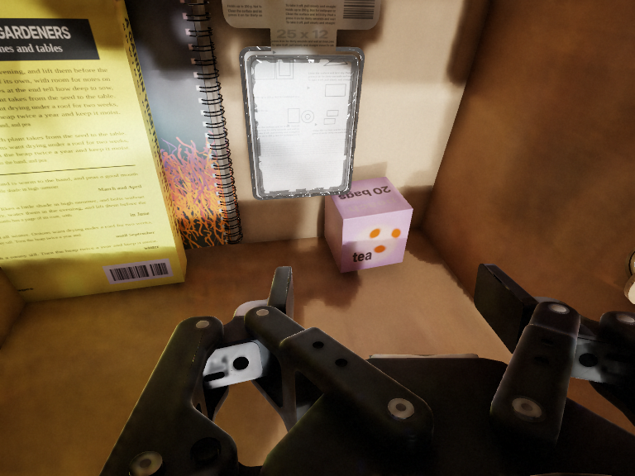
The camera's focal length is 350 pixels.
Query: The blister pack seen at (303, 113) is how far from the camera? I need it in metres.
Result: about 0.262 metres
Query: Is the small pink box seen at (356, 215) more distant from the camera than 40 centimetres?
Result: no
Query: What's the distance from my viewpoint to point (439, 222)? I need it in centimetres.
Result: about 36.2 centimetres
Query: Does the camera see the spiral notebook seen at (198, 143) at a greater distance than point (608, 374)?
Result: yes
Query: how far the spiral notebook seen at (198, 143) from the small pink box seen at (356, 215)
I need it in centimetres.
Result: about 13.6 centimetres
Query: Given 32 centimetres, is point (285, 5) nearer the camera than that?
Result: yes
